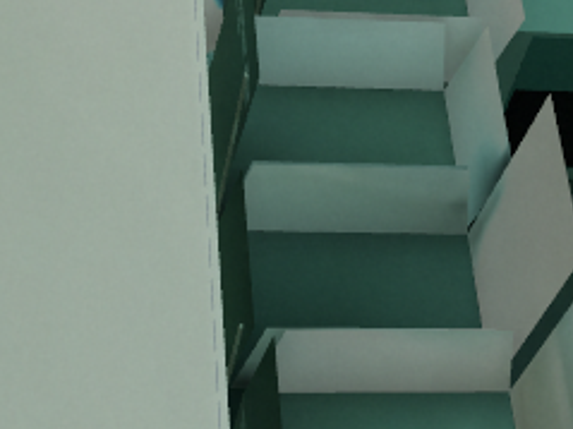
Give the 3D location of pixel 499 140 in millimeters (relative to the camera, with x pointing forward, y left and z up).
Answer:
(832, -99, 34)

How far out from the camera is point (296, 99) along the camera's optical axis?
88.4 centimetres

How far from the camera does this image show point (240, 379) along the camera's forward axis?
785mm

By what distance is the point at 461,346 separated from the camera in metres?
0.777

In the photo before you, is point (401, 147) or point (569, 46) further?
point (569, 46)

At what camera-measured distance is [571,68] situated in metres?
0.960

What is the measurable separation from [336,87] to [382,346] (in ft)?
0.582

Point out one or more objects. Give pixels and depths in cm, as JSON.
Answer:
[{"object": "green carton", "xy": [372, 269], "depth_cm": 83.5}]

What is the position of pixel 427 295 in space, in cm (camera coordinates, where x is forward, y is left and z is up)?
(83.2, -6.5, -3.8)

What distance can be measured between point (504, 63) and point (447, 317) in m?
0.184

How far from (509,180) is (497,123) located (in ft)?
0.138

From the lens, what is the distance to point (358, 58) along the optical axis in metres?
0.877

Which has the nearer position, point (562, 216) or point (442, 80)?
point (562, 216)

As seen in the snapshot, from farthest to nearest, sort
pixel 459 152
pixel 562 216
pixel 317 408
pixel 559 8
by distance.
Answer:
pixel 559 8 > pixel 459 152 > pixel 317 408 > pixel 562 216

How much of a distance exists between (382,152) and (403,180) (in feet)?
0.192

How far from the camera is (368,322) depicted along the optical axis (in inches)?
32.25

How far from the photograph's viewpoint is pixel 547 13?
0.941 meters

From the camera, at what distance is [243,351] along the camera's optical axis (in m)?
0.801
